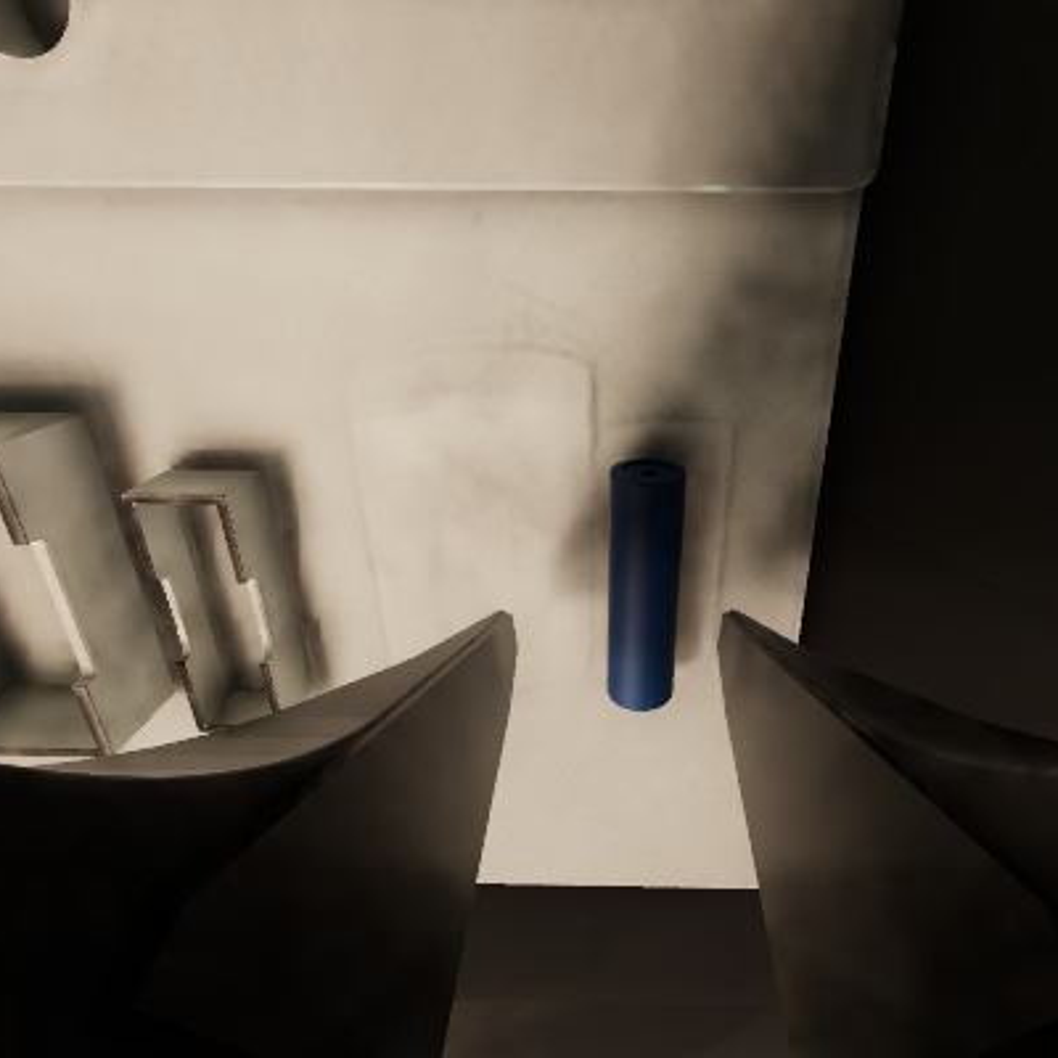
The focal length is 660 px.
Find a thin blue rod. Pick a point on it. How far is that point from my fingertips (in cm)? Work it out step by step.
Where the fingertips would meet: at (617, 627), depth: about 12.6 cm
Thin blue rod: at (641, 490), depth: about 11.6 cm
Forward = object depth - fingertip depth = 11.6 - 12.6 = -1.0 cm
Right of the fingertips: about 0.4 cm
Down from the fingertips: about -2.5 cm
Distance = sqrt(forward^2 + right^2 + down^2) = sqrt((-1.0)^2 + 0.4^2 + (-2.5)^2) = 2.7 cm
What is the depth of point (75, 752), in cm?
13.5
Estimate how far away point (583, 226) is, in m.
0.111
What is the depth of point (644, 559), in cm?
12.1
